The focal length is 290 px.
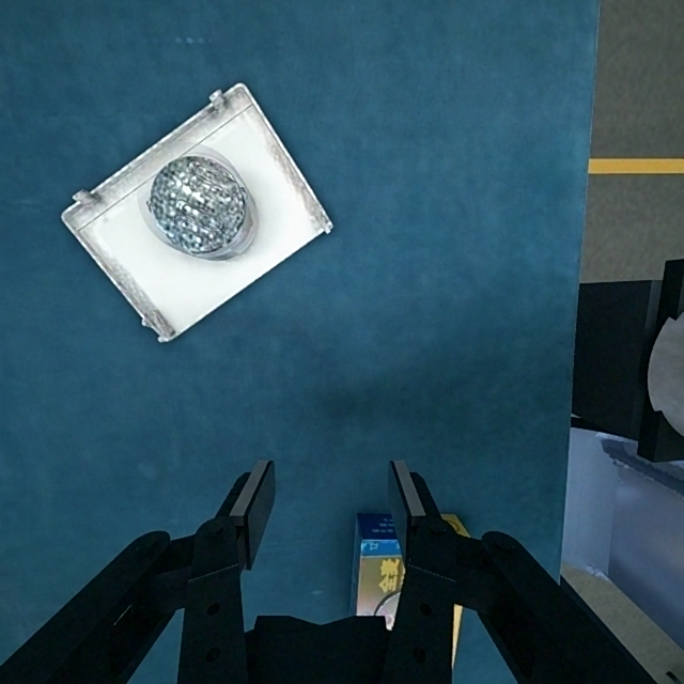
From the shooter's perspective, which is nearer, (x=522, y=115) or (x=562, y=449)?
(x=522, y=115)

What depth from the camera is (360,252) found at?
0.211 meters

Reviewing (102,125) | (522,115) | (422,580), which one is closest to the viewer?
(422,580)

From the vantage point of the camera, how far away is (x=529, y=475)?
0.832 ft

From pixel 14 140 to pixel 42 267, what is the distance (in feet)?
0.252

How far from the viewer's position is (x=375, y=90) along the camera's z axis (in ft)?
0.641

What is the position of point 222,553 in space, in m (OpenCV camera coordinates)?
(-0.035, 0.062, 0.085)

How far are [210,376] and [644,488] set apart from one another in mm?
507

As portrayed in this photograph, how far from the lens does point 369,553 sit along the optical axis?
8.55 inches

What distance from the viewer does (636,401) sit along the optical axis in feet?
0.836

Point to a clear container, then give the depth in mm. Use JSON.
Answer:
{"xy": [226, 253], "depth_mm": 177}

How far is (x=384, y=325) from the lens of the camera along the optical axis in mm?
221

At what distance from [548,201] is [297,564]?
35.2 centimetres

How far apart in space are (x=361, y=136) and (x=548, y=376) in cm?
23.5

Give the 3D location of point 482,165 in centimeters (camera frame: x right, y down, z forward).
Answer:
(10.1, -12.7, 20.9)

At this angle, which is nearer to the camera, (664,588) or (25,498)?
(25,498)

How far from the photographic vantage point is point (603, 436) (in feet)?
1.356

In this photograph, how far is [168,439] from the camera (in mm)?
218
